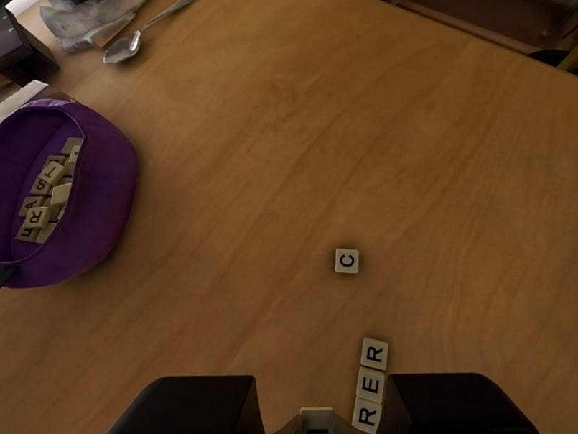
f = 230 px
1. the tile at [36, 215] relative to the jaws, all three axes please
1: right by 247 mm / up by 98 mm / forward by 100 mm 2: left by 247 mm / up by 98 mm / forward by 100 mm 3: left by 247 mm / down by 98 mm / forward by 100 mm 4: right by 247 mm / down by 98 mm / forward by 100 mm
2: left by 247 mm / up by 98 mm / forward by 100 mm
